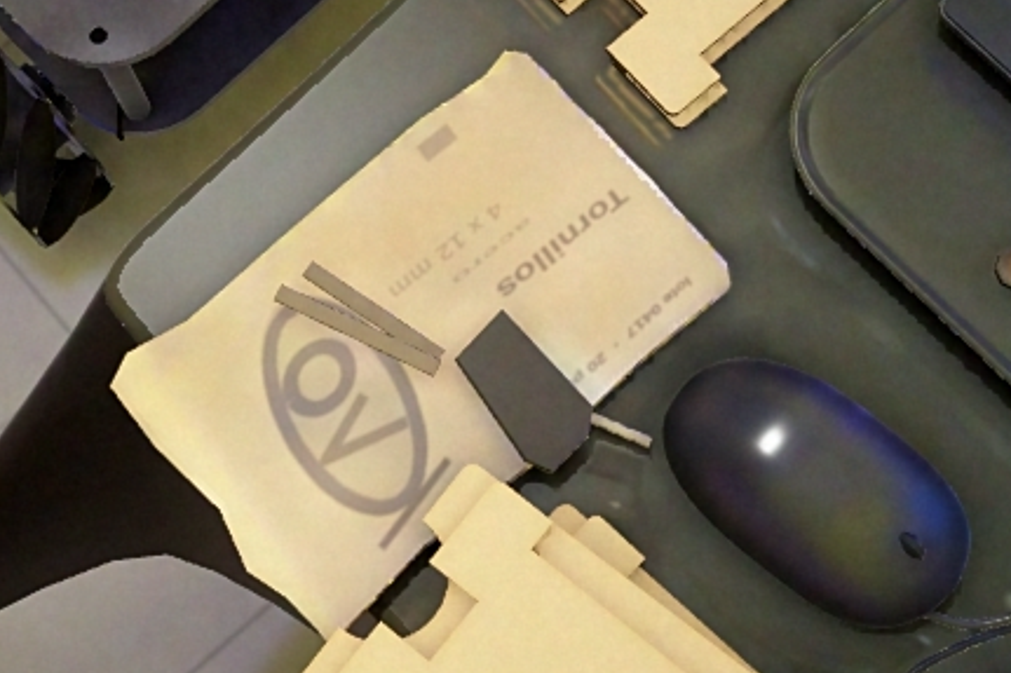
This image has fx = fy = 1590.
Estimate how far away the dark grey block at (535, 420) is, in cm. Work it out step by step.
True span ≈ 2.8 cm
Opposite edges: (514, 446), (569, 381)
Apparent span = √((569 − 514)² + (446 − 381)²) = 85 px
Depth = focal length × true span ÷ apparent span = 1590 × 2.8 ÷ 85 = 52.4 cm
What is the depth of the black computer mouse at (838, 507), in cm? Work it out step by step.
True span ≈ 10.1 cm
Opposite edges: (684, 384), (948, 595)
Apparent span = √((948 − 684)² + (595 − 384)²) = 338 px
Depth = focal length × true span ÷ apparent span = 1590 × 10.1 ÷ 338 = 47.5 cm
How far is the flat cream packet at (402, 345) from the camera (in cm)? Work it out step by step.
True span ≈ 17.8 cm
Opposite edges: (218, 508), (622, 152)
Apparent span = √((622 − 218)² + (508 − 152)²) = 538 px
Depth = focal length × true span ÷ apparent span = 1590 × 17.8 ÷ 538 = 52.6 cm
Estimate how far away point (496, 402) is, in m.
0.507
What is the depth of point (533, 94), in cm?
53.5
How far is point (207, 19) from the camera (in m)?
1.209
